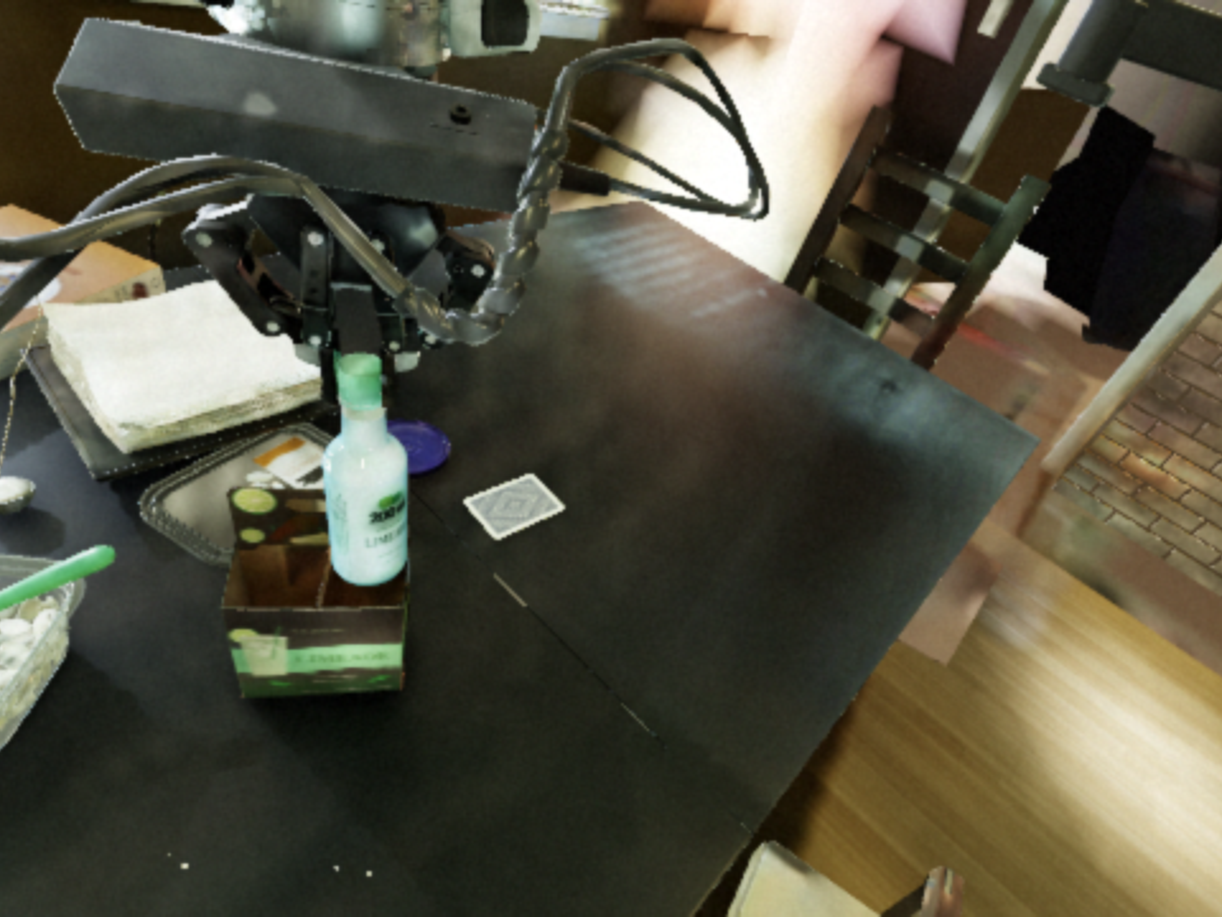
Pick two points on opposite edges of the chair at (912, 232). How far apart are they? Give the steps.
Actual span ≈ 40.3 cm
Edge pixels: (832, 184), (989, 278)
Span in pixels = √((989 - 832)² + (278 - 184)²) = 183 px
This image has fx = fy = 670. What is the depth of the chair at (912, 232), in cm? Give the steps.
Depth = focal length · actual span / span in pixels = 670 · 40.3 / 183 = 147.5 cm
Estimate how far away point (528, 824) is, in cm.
48.6
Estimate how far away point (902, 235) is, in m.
1.480
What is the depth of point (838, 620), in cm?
71.4
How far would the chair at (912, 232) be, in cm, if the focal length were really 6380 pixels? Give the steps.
Depth = focal length · actual span / span in pixels = 6380 · 40.3 / 183 = 1405.0 cm
